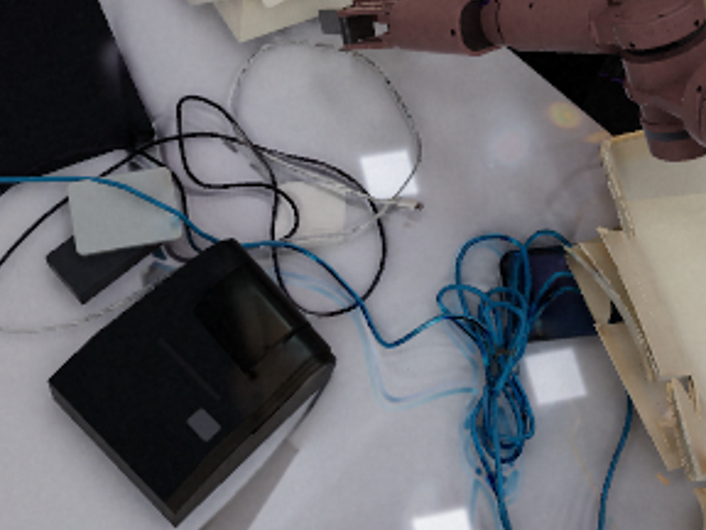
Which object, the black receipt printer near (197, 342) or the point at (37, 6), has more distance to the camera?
the point at (37, 6)
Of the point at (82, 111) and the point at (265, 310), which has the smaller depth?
the point at (265, 310)
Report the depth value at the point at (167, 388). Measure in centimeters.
83.1 cm
